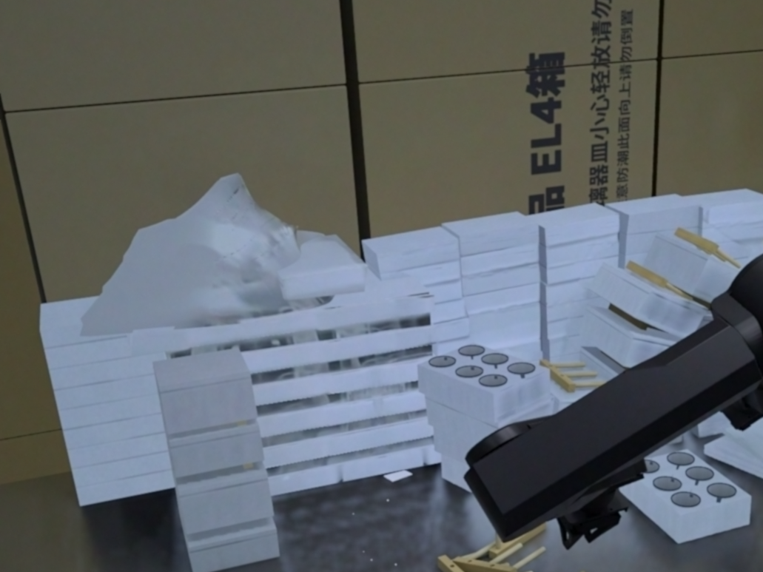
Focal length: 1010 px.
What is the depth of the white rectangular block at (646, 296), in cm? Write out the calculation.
Physical span ≈ 24.2 cm
Opposite edges: (598, 270), (699, 325)
Span in pixels = √((699 − 598)² + (325 − 270)²) = 115 px
Distance = focal length × physical span ÷ span in pixels = 1010 × 24.2 ÷ 115 = 212.5 cm
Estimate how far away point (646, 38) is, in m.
2.168
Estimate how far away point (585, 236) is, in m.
2.119
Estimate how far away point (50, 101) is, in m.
1.803
